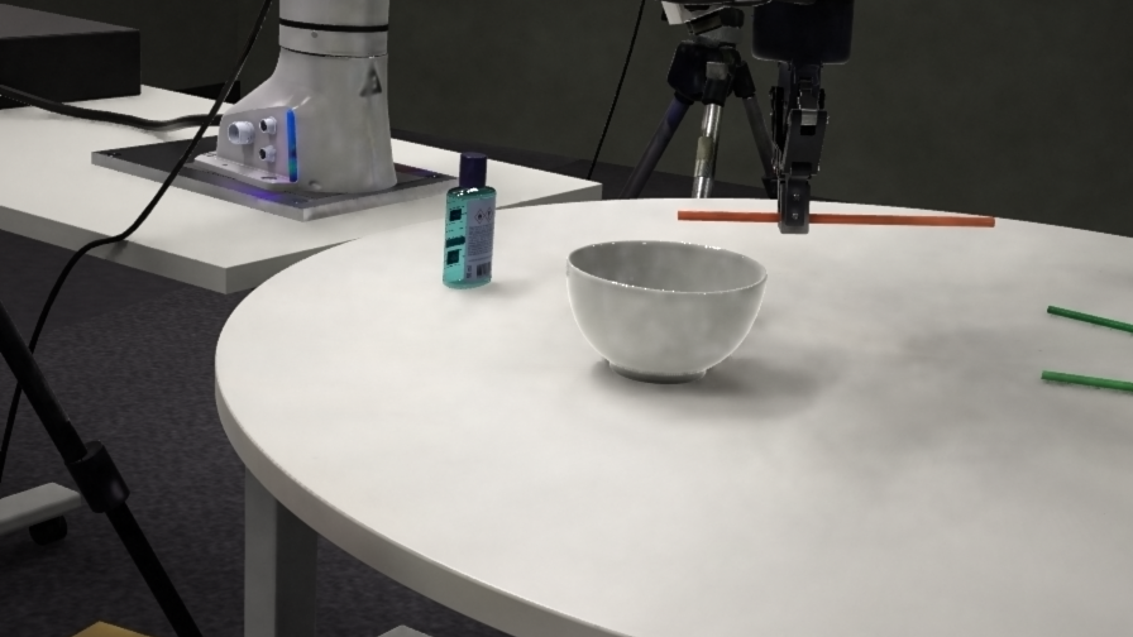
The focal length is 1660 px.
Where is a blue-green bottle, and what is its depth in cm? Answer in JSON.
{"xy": [474, 242], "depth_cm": 142.9}
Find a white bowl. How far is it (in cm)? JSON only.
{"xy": [634, 305], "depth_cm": 117.7}
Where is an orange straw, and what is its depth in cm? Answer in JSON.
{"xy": [813, 218], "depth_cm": 125.9}
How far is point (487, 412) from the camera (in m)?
1.144
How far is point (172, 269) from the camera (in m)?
1.493
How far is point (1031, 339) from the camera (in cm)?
143.0
